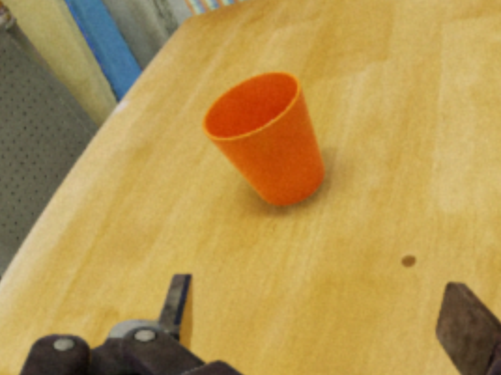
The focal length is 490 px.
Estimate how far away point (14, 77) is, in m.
1.07
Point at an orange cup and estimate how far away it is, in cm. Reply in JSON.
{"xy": [281, 125], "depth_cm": 31.7}
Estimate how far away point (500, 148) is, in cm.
32.0
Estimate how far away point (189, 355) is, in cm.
10.5
